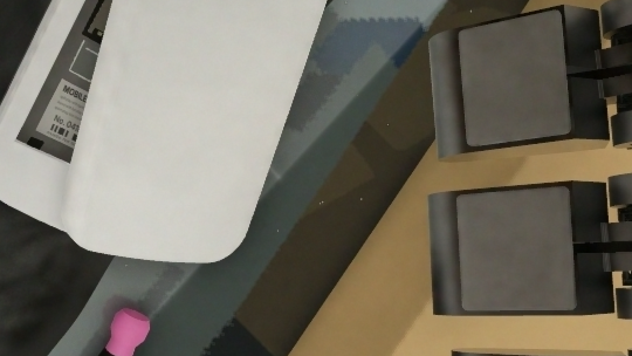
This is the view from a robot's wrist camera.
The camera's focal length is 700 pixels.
> Given the surface at column 561, row 245 and the white back cover @ column 186, row 63, return the one closer to the camera. Return JSON.
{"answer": "surface at column 561, row 245"}
> camera to the surface at column 419, row 333 distance pls
Answer in inches. Return JSON.
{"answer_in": 8.6}
> camera to the surface at column 308, row 351 distance pls
Answer in inches. Return JSON.
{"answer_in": 9.6}
